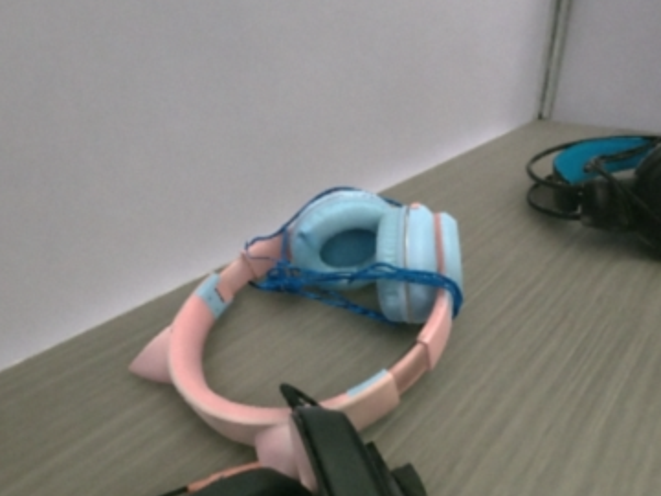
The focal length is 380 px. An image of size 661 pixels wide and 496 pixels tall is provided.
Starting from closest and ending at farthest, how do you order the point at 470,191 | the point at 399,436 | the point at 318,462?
the point at 318,462 → the point at 399,436 → the point at 470,191

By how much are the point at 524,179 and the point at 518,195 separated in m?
0.057

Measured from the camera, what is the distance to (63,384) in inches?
11.01

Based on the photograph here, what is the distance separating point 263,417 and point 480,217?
0.315 m

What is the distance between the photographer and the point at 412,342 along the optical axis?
257mm

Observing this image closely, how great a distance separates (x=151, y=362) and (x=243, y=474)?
0.156 m

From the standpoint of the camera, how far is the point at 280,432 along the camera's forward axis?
0.596 ft

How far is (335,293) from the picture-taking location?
32.4cm

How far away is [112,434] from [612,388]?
0.293m

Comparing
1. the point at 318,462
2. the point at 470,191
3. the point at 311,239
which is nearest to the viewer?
the point at 318,462

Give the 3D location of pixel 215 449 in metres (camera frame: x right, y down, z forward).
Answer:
(-0.060, 0.112, 0.213)

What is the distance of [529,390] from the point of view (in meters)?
0.206

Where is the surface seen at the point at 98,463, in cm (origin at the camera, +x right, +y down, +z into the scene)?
(-12.3, 11.9, 21.9)

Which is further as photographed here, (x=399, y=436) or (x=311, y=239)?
(x=311, y=239)

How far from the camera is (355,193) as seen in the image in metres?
0.297

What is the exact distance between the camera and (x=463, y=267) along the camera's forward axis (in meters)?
0.327

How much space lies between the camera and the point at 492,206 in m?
0.424

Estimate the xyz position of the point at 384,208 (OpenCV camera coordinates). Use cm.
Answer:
(4.5, -2.9, 29.5)

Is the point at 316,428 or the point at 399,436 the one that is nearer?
the point at 316,428

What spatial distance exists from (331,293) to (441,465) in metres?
0.161

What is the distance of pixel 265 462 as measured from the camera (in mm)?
182

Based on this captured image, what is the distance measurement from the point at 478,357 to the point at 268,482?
163mm
